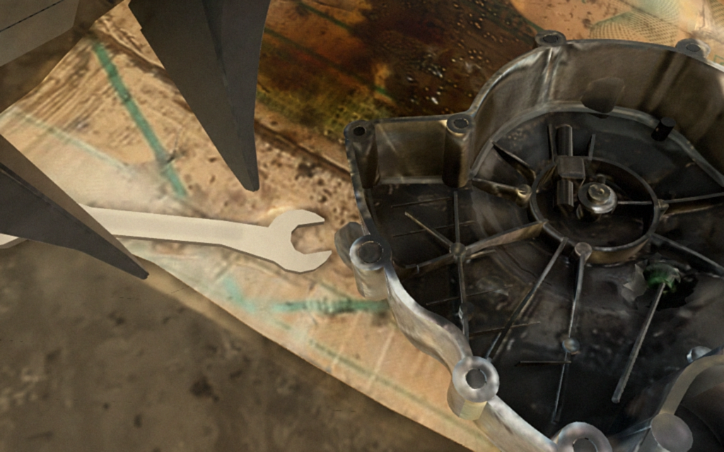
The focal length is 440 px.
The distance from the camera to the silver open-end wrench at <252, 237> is 0.322 m.
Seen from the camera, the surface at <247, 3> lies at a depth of 0.108 m.
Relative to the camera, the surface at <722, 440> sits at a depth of 0.242 m.
